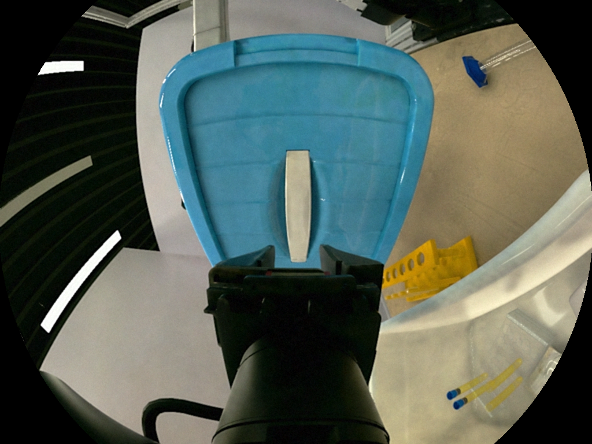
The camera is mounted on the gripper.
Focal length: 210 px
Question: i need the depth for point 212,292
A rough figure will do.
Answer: It's 8 cm away.

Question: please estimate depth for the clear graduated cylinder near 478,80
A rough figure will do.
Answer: The depth is 15 cm.

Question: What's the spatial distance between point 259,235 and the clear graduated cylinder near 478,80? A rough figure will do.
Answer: Looks like 37 cm.

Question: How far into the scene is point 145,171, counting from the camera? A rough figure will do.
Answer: I'd say 63 cm.

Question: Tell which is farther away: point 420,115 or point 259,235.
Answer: Point 259,235 is further.

